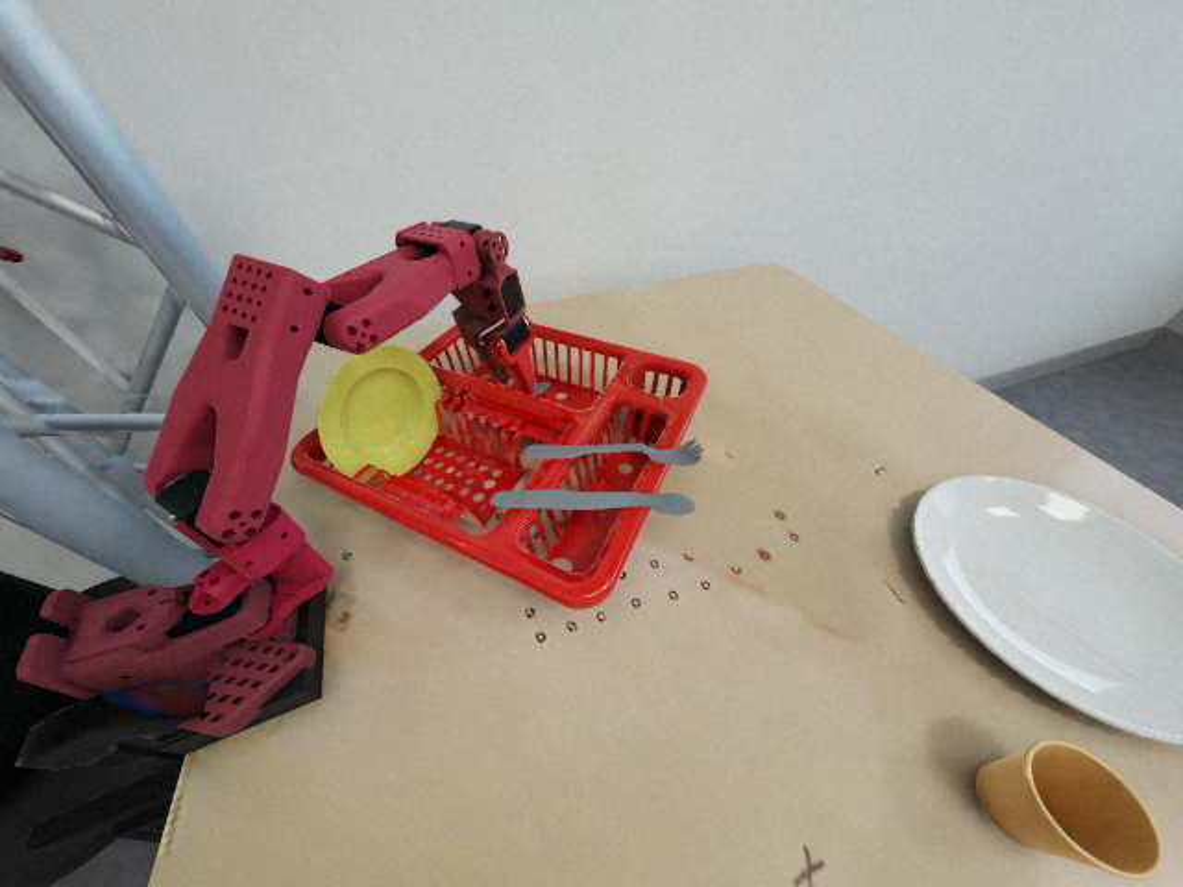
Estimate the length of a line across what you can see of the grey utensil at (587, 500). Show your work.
Physical size ≈ 14.7 cm
Opposite edges: (493, 496), (694, 505)
Size in pixels = √((694 - 493)² + (505 - 496)²) = 201 px
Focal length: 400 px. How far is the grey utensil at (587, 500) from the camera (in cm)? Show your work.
Depth = focal length × physical size / size in pixels = 400 × 14.7 / 201 = 29.3 cm
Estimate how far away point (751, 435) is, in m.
0.431
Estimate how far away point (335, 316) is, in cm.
22.2
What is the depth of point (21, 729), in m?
0.375
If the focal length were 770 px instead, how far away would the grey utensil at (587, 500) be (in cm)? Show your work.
Depth = focal length × physical size / size in pixels = 770 × 14.7 / 201 = 56.3 cm
